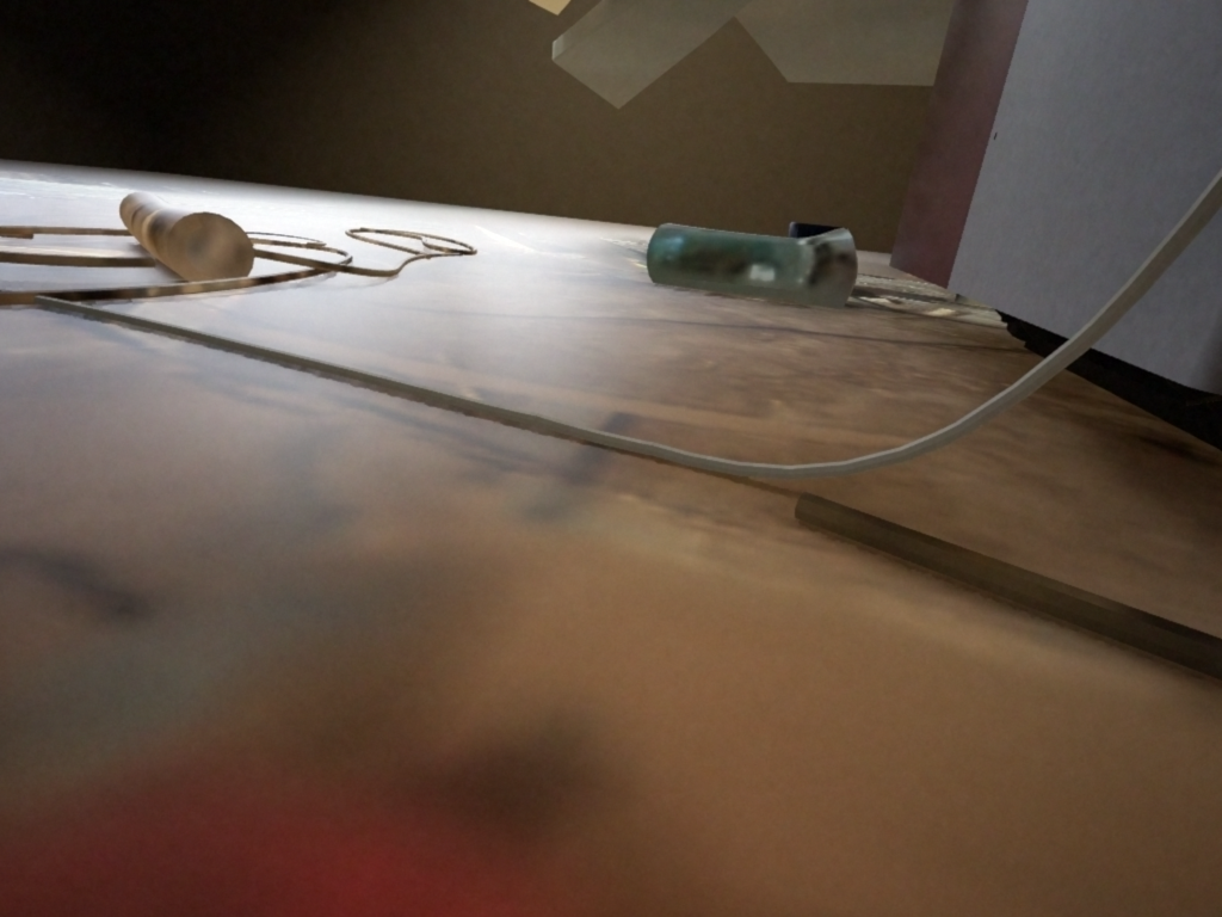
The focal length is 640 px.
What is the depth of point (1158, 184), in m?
0.193
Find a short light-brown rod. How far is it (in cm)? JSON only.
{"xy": [218, 253], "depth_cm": 46.0}
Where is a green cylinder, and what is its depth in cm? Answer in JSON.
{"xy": [684, 253], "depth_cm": 72.1}
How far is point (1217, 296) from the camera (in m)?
0.157
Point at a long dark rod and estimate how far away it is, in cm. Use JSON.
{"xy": [1168, 646], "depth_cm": 13.7}
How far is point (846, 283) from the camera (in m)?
0.677
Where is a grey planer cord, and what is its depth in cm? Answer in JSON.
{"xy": [951, 432], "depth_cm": 18.1}
